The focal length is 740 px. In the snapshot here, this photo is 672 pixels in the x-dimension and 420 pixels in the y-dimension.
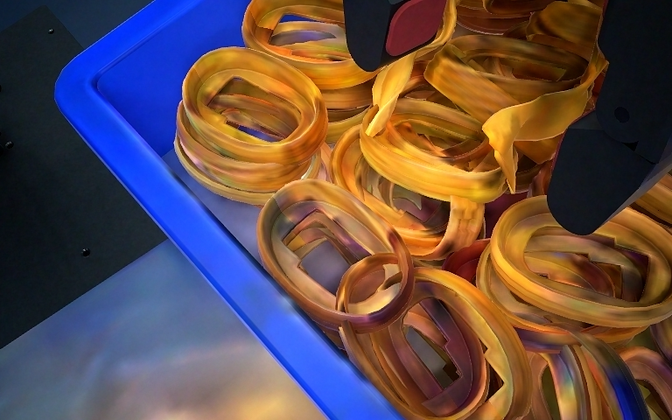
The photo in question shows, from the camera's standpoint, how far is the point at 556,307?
0.344m

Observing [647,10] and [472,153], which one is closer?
[647,10]

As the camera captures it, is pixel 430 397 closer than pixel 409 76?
Yes

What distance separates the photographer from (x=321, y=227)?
1.434 feet

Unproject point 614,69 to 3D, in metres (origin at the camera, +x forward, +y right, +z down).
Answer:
(0.249, 0.093, -0.047)

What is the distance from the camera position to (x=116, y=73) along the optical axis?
1.428 ft

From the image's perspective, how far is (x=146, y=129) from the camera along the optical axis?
48.8 cm

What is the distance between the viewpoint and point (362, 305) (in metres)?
0.364

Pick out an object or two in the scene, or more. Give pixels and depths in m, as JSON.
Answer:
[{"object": "twisted yellow-orange strip", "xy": [387, 79], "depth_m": 0.417}]

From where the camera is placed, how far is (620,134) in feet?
0.851

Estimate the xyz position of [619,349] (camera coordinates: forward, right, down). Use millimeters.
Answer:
(375, 143, 71)

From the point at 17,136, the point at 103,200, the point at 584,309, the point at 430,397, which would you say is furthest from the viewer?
the point at 17,136

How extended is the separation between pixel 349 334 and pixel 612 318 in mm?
120

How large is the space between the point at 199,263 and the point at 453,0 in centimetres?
20.0

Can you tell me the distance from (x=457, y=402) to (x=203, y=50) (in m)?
0.268

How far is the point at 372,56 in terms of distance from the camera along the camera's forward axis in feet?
1.168

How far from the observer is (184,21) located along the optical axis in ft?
1.458

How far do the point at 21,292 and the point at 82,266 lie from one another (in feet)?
0.262
